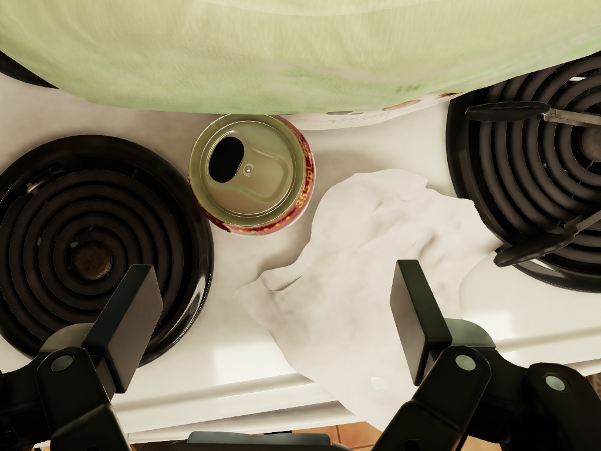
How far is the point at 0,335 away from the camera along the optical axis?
11.84 inches

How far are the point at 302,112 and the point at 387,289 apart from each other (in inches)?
7.05

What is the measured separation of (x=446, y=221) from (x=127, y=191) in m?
0.246

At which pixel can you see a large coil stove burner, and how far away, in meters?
(539, 174), 0.287 meters

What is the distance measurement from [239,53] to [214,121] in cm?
8.2

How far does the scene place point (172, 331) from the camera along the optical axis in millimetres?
294

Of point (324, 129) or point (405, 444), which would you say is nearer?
point (405, 444)

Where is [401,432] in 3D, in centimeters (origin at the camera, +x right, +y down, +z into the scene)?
(1.9, 4.0, 7.2)

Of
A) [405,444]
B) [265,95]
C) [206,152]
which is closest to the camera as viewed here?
[405,444]

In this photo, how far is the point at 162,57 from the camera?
0.104 meters

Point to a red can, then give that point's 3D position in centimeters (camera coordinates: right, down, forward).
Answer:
[236, 165], at (-4.8, -4.4, 27.9)

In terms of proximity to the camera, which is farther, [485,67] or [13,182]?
[13,182]

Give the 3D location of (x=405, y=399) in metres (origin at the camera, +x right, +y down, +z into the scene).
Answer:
(0.082, 0.135, 0.291)

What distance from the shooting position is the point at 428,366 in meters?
0.101

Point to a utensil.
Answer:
[504,113]

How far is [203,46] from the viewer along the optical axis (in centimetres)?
9.7

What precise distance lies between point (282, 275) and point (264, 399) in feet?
0.333

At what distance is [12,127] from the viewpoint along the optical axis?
0.298 m

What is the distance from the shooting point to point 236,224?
176 mm

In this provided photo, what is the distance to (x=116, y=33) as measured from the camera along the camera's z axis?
3.71 inches
